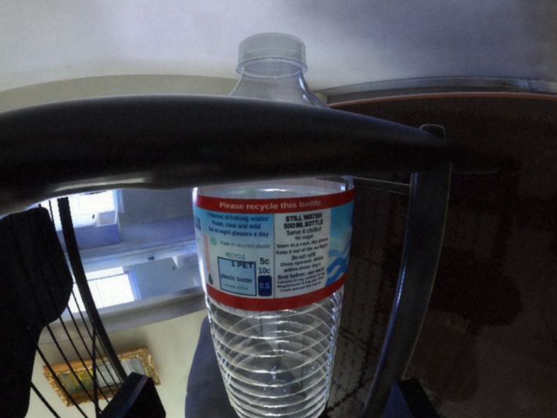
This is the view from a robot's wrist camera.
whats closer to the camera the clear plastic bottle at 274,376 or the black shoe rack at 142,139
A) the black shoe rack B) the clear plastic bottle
A
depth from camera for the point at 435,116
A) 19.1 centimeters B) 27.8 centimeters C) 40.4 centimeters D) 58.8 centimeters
A
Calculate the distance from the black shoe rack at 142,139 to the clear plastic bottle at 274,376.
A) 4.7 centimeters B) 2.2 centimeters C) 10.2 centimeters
C
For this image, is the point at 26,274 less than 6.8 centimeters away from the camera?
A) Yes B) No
B
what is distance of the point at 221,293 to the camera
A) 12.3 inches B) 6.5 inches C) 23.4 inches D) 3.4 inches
D
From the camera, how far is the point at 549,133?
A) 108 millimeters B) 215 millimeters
A
